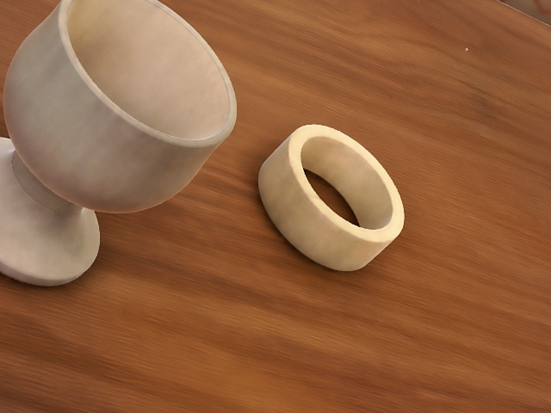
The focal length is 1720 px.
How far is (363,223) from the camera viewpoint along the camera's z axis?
19.37 inches

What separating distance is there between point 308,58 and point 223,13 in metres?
0.032

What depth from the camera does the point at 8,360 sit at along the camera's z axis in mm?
376

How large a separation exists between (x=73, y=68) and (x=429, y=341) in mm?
165

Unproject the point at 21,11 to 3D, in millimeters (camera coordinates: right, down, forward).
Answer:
(-68, -52, 458)

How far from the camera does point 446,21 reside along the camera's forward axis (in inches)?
24.05

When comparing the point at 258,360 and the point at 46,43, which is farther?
the point at 258,360

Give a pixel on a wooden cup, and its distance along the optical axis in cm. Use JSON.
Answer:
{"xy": [139, 103], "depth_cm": 39.6}

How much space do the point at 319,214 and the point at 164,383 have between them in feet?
0.258

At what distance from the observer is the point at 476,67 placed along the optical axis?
60.3cm

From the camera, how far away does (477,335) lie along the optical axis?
498 millimetres

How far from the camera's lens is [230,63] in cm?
50.6

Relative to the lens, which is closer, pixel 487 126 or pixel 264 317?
pixel 264 317

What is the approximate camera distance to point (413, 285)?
49.4cm

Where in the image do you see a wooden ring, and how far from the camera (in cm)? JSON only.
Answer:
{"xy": [313, 215], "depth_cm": 46.1}

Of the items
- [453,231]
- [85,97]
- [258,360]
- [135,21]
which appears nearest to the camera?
[85,97]

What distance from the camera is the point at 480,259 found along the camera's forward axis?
52.6 cm

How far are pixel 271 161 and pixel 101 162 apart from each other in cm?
11.7

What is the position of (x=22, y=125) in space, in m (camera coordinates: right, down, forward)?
(-0.054, -0.017, 0.367)
